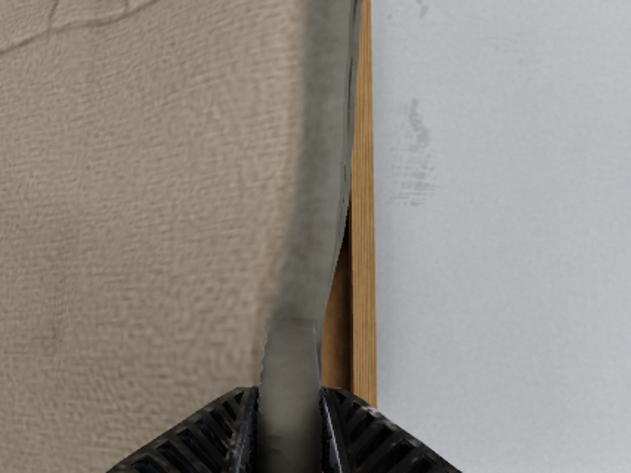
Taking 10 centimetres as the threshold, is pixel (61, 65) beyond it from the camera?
Yes
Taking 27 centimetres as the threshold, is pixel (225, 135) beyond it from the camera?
No
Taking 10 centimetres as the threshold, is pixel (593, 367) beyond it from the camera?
Yes
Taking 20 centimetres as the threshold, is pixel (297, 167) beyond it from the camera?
No
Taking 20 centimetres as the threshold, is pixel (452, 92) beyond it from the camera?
Yes
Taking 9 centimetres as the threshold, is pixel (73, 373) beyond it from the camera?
Yes
